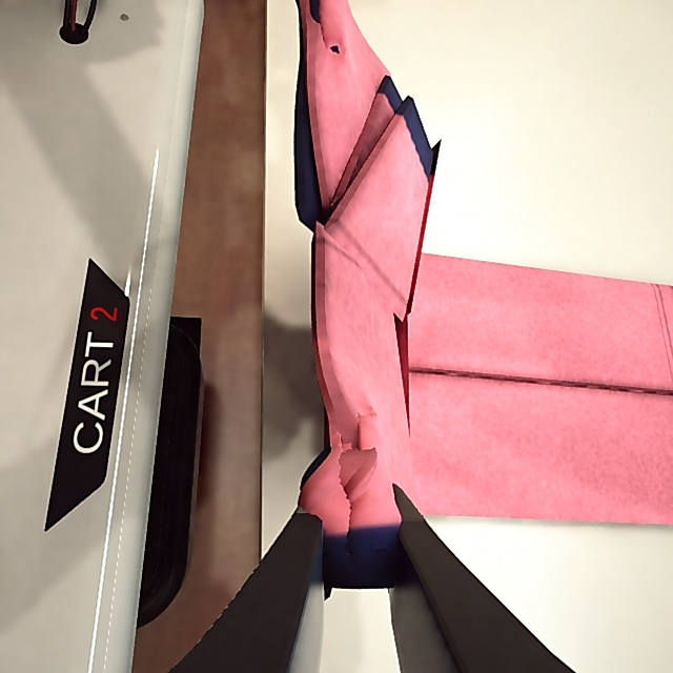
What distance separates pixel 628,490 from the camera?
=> 313 millimeters.
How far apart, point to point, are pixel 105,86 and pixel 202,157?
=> Roughly 924 millimeters.
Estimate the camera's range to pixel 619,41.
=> 466 millimeters, roughly.
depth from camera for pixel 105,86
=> The camera is 340 millimeters from pixel 105,86.
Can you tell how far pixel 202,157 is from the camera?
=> Depth: 1211 millimeters.
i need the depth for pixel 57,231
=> Its depth is about 301 millimeters.
